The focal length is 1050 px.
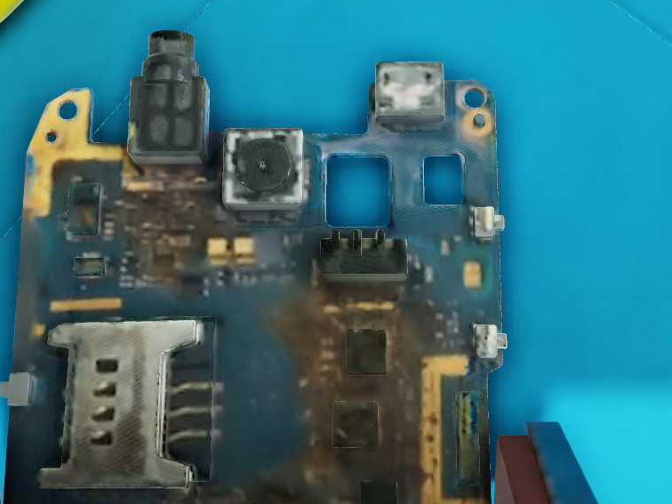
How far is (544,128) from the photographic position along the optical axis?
141 millimetres

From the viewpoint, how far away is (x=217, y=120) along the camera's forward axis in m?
0.14

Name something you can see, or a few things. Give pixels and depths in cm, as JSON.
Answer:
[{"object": "phone circuit board", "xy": [233, 351], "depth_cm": 11.8}]

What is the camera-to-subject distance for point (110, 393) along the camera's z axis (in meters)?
0.12

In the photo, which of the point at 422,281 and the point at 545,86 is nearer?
the point at 422,281

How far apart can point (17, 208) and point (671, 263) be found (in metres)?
0.09

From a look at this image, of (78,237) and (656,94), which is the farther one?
(656,94)

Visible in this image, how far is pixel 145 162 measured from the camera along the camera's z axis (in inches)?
4.81

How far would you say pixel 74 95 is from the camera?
12.5 centimetres

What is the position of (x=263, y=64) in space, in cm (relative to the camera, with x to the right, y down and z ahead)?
(-1.0, -2.6, 14.3)

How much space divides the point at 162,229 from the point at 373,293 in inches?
1.00

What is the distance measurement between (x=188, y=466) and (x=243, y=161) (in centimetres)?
3.4

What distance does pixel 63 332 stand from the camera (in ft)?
0.39

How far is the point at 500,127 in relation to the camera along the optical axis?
14.1 cm

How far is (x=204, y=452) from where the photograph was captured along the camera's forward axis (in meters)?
0.12

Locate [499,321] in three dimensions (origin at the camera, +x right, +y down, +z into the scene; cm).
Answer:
(1.8, 0.8, 11.8)

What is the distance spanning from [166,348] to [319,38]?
0.05 m

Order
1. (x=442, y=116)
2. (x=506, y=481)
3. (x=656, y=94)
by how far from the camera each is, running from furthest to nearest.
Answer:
(x=656, y=94)
(x=442, y=116)
(x=506, y=481)
